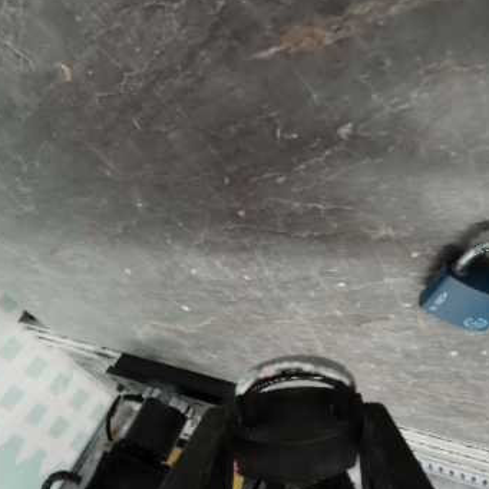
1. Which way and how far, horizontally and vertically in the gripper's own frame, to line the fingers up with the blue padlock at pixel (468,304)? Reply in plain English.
It's 8.2 cm to the right and 3.1 cm down in the gripper's frame.
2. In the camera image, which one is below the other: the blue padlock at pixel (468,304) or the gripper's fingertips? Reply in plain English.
The gripper's fingertips appear below the blue padlock at pixel (468,304) in the camera image.
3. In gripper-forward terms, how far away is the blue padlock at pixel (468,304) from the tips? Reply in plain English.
I'd say 8.3 cm.
